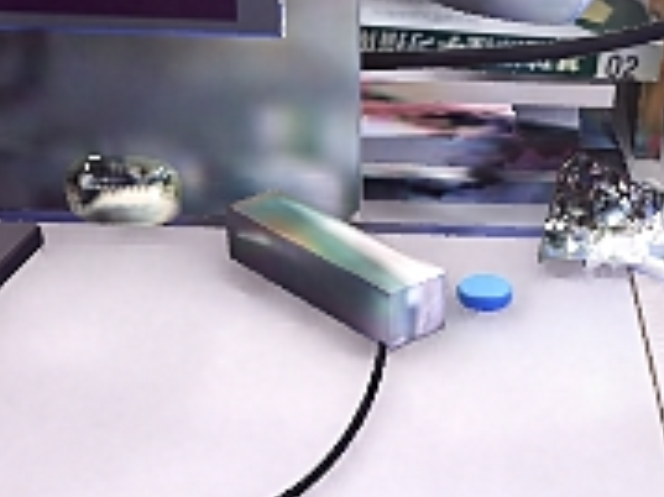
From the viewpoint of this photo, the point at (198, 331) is three hundred fifty-two millimetres away.
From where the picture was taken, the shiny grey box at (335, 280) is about three hundred forty-seven millimetres away.
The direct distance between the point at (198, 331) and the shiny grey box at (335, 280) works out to forty-five millimetres.
